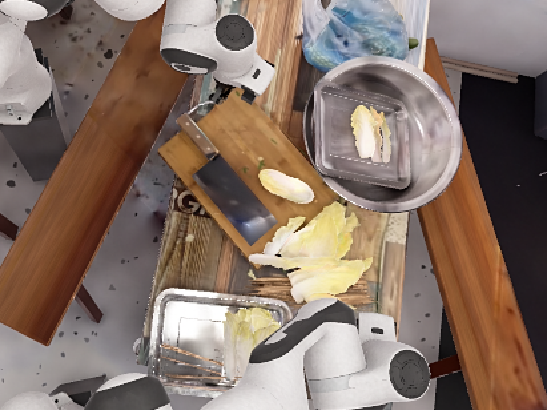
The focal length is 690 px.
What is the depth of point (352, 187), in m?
1.60
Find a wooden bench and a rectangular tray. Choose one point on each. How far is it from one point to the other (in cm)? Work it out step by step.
Wooden bench: at (65, 210), depth ≈ 181.0 cm
Rectangular tray: at (332, 119), depth ≈ 154.9 cm
Difference in the image plane ≈ 69.0 cm
Depth difference = 181.0 − 154.9 = 26.1 cm
Distance = √(difference in the image plane² + depth difference²) = √(69.0² + 26.1²) = 73.8 cm
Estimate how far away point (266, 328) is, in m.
1.40
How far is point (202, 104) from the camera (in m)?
1.62
